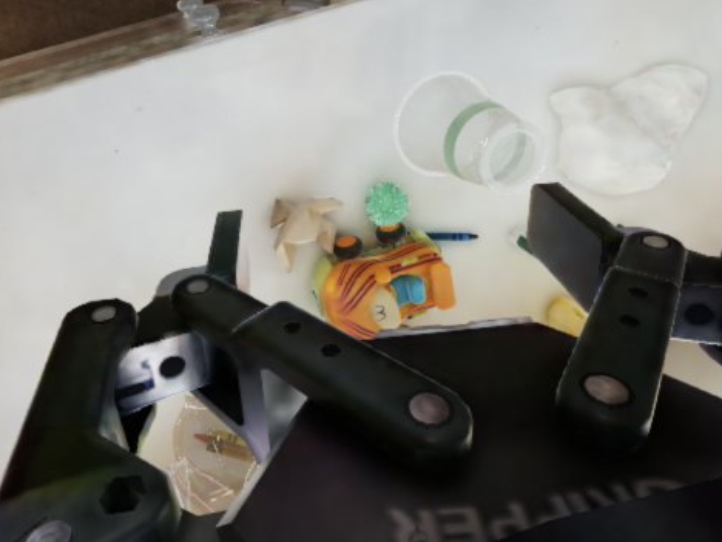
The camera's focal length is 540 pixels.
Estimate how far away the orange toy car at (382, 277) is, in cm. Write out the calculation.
True size ≈ 11.9 cm
Edge pixels: (316, 303), (440, 255)
Size in pixels = √((440 − 316)² + (303 − 255)²) = 133 px
Depth = focal length × true size ÷ size in pixels = 540 × 11.9 ÷ 133 = 48.3 cm
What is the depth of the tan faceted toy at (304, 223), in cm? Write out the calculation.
True size ≈ 6.5 cm
Edge pixels: (277, 259), (326, 196)
Size in pixels = √((326 − 277)² + (259 − 196)²) = 80 px
Depth = focal length × true size ÷ size in pixels = 540 × 6.5 ÷ 80 = 43.9 cm
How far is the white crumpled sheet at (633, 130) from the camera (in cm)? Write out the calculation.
True size ≈ 10.6 cm
Edge pixels: (621, 80), (648, 188)
Size in pixels = √((648 − 621)² + (188 − 80)²) = 111 px
Depth = focal length × true size ÷ size in pixels = 540 × 10.6 ÷ 111 = 51.6 cm
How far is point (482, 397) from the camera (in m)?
0.085
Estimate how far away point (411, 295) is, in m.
0.483
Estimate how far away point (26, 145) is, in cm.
40.7
